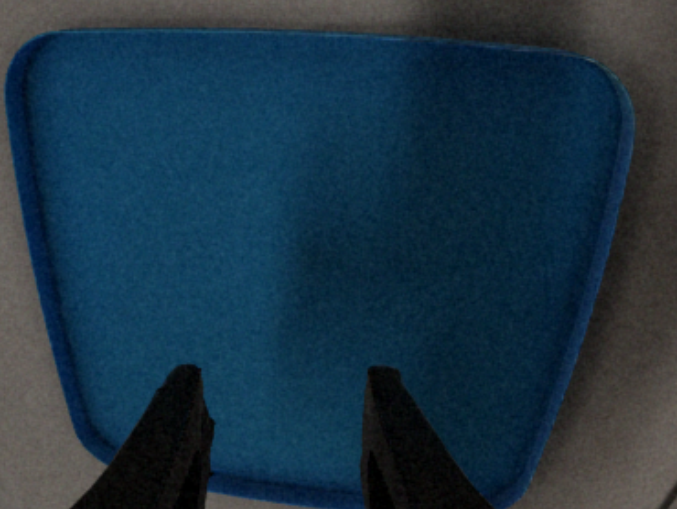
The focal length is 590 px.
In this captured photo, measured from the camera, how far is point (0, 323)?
8.53 inches

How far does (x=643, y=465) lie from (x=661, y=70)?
16.7 cm

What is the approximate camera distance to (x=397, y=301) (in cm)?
18.8

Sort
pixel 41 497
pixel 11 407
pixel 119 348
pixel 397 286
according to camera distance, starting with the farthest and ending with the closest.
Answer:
pixel 41 497, pixel 11 407, pixel 119 348, pixel 397 286

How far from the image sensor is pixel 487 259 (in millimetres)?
177

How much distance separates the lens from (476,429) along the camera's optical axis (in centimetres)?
21.3

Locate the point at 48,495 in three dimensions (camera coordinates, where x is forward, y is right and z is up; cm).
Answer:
(27.7, -15.3, -13.7)

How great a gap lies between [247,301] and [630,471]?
17.8 cm

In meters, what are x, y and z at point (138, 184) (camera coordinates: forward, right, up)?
(0.176, -0.063, 0.021)

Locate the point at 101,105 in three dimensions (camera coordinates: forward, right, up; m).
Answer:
(0.164, -0.072, 0.044)

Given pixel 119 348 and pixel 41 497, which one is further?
pixel 41 497

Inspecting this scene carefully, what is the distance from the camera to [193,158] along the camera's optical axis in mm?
170

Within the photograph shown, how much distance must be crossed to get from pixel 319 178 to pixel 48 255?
0.104 m

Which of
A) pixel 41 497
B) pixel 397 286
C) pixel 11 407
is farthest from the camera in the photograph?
pixel 41 497

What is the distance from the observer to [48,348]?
21.9cm

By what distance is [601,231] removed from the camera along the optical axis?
16.6cm

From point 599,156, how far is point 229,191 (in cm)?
11.1

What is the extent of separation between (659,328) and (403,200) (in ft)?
0.346

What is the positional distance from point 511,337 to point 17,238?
0.585 ft

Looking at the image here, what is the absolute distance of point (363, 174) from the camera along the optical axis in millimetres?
168

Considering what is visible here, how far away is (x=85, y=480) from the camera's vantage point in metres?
0.262

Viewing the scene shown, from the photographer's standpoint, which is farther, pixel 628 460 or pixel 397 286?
pixel 628 460

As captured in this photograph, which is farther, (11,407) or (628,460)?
(11,407)
